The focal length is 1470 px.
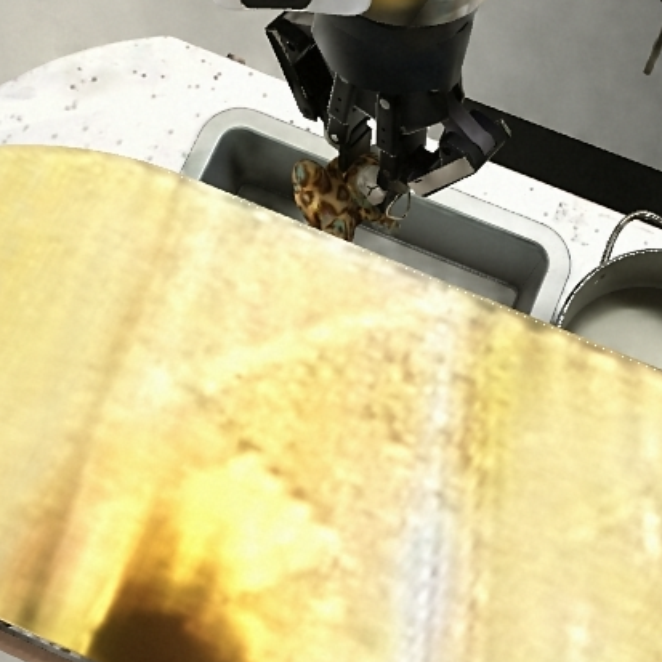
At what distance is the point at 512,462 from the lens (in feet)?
1.522

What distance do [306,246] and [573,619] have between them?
146 mm

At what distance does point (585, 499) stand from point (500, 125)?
29.2cm

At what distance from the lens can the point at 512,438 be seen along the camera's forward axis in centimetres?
46.6

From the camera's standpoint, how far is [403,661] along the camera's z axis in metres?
0.447

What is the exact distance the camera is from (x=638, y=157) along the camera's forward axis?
1.560 meters

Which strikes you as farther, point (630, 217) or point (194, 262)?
point (630, 217)

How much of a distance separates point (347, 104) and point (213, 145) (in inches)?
9.32

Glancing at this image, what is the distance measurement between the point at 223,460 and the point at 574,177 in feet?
3.629

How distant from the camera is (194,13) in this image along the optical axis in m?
1.614

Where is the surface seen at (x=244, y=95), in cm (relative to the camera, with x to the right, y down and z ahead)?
(-5.6, -15.4, 96.1)

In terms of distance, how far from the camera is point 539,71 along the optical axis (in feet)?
5.217

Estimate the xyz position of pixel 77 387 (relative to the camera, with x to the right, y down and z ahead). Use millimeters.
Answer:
(-80, 18, 472)

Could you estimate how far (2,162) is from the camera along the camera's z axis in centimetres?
49.4

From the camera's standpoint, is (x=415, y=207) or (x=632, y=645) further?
(x=415, y=207)

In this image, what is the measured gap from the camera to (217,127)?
0.953m

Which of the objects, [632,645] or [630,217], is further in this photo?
[630,217]
